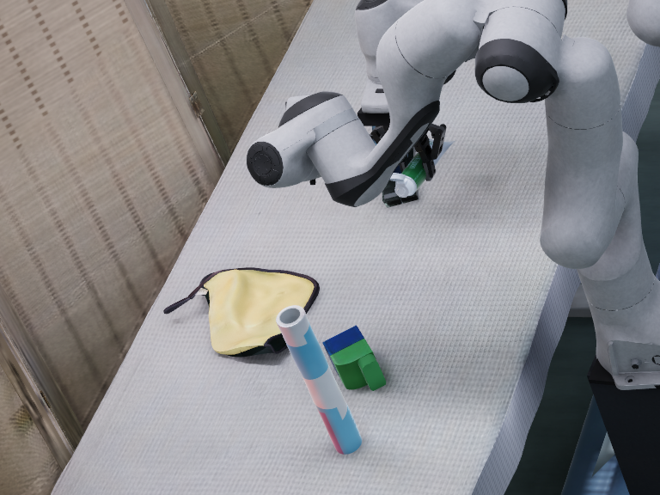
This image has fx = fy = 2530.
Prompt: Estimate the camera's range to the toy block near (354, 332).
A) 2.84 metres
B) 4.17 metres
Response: B

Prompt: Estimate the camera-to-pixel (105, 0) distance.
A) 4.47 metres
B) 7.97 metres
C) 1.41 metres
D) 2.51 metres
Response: A

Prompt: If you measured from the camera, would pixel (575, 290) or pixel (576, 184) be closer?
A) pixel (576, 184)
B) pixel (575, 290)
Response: A

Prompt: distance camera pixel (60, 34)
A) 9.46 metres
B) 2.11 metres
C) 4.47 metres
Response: C

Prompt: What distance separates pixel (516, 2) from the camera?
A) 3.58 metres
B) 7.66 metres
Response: A

